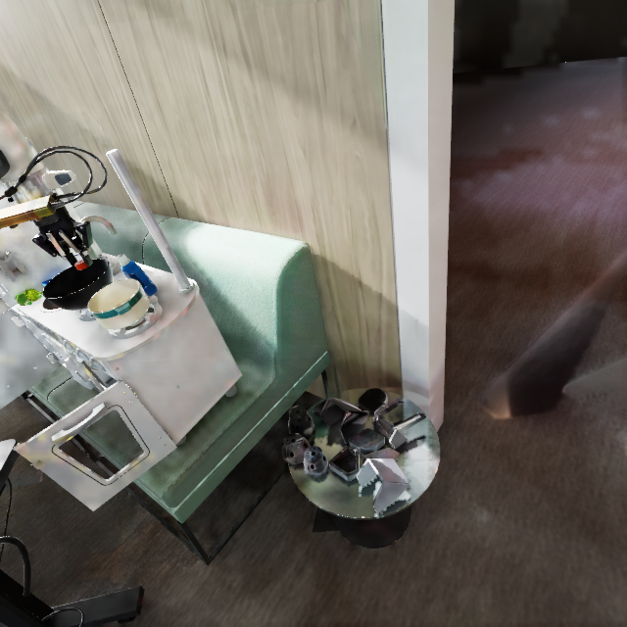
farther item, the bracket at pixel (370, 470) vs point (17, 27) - Point (17, 27)
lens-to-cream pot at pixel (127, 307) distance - 886 mm
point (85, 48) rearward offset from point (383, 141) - 490 mm
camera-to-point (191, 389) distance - 1163 mm
